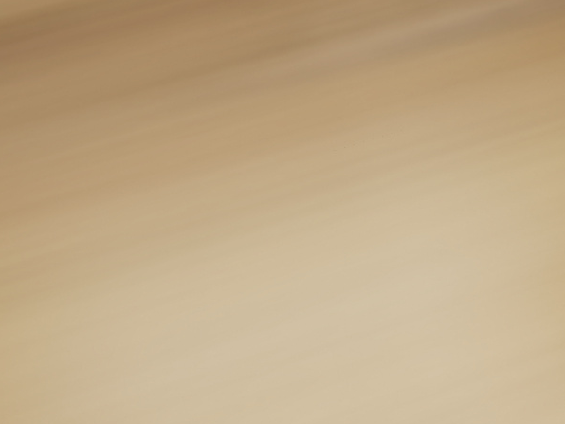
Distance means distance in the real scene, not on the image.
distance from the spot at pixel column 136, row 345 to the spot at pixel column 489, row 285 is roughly nine centimetres
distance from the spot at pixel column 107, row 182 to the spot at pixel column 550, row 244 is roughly twelve centimetres
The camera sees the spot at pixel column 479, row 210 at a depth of twenty-six centimetres.
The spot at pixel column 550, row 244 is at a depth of twenty-six centimetres.
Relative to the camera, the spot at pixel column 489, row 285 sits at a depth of twenty-five centimetres.
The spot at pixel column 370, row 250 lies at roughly twenty-six centimetres from the camera.
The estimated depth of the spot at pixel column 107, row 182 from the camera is twenty-seven centimetres.
